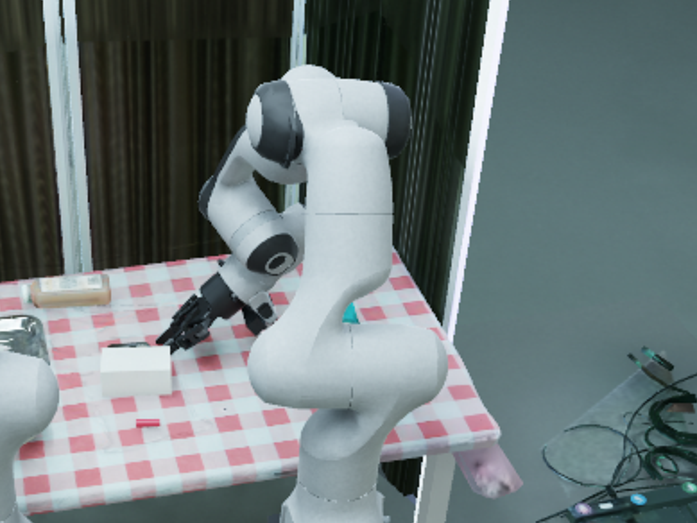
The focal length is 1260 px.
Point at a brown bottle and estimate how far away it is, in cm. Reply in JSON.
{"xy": [56, 292], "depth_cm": 230.0}
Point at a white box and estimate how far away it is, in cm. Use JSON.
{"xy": [120, 378], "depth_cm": 210.8}
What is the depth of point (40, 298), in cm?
229.9
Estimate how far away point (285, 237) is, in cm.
200.3
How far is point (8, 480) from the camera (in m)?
1.667
